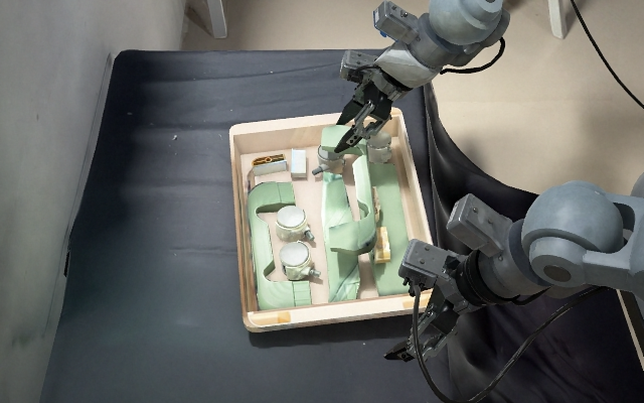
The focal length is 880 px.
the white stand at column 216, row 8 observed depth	2.27 meters
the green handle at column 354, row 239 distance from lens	1.23 meters
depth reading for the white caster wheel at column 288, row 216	1.34 meters
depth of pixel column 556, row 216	0.83 meters
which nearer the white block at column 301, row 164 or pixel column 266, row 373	Pixel column 266, row 373
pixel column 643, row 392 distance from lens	1.43 meters
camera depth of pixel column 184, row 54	1.67 meters
